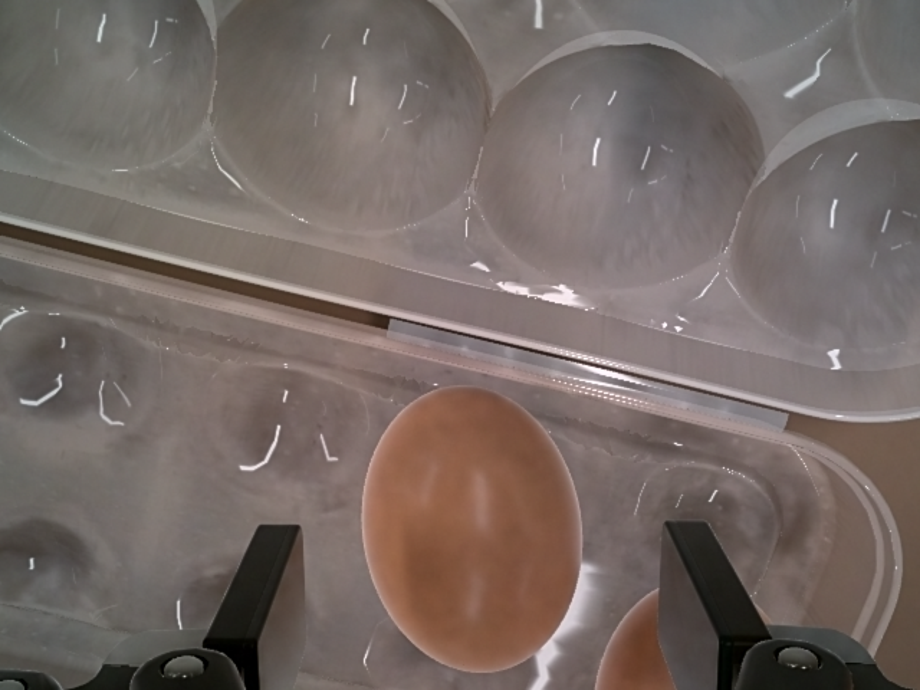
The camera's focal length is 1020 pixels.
**how far r the fingers from the brown egg at <459, 538>**
The fingertips are 1.3 centimeters from the brown egg at <459, 538>.

**how far r the fingers from the spot at <479, 546>**
The fingertips are 1.3 centimeters from the spot at <479, 546>.

**how far r the fingers from the spot at <460, 607>**
The fingertips are 1.8 centimeters from the spot at <460, 607>.

**how far r the fingers from the spot at <426, 465>**
The fingertips are 2.4 centimeters from the spot at <426, 465>.

